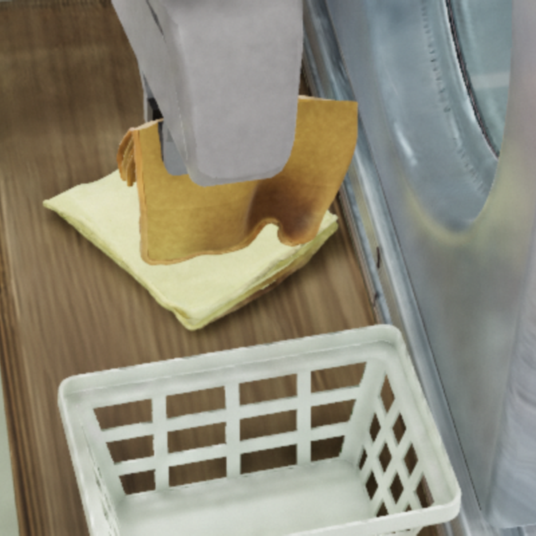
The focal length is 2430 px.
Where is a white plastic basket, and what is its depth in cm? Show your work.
Pixel: (302, 496)
Edges: (77, 483), (435, 423)
Size in the image = √((435 − 77)² + (483 − 423)²) = 363 px
True size ≈ 15.0 cm
Depth = focal length × true size ÷ size in the image = 2430 × 15.0 ÷ 363 = 100.4 cm
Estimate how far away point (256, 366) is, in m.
1.024
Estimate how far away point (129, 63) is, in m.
1.229
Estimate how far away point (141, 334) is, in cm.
110.5
